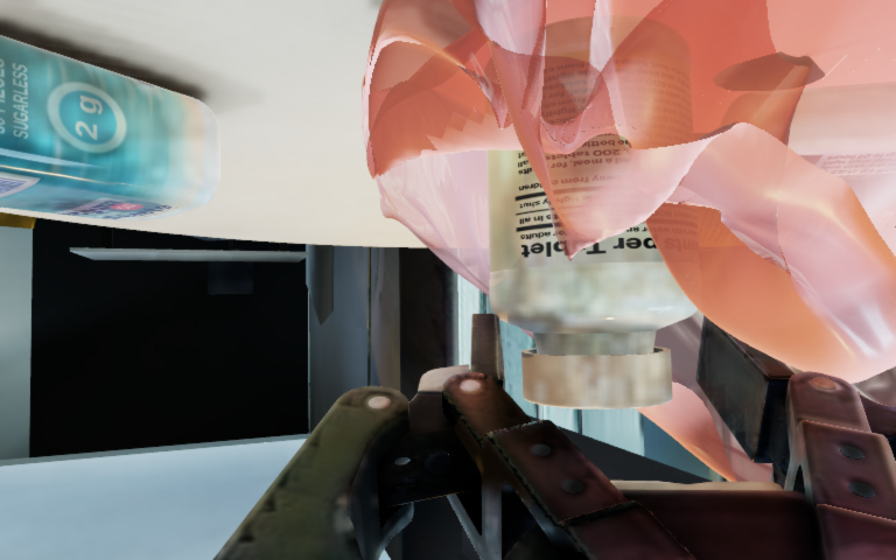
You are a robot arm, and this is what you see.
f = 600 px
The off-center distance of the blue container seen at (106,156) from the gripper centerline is 0.13m left.
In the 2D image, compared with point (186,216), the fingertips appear lower.
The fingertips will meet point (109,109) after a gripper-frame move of 0.13m left, 0.06m up and 0.01m forward.
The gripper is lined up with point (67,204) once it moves 0.15m left and 0.03m up.
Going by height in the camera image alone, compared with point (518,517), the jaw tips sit higher.
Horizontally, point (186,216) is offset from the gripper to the left.
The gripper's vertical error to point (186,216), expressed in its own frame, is 0.03m down.
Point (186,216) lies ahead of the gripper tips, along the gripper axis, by 0.27m.
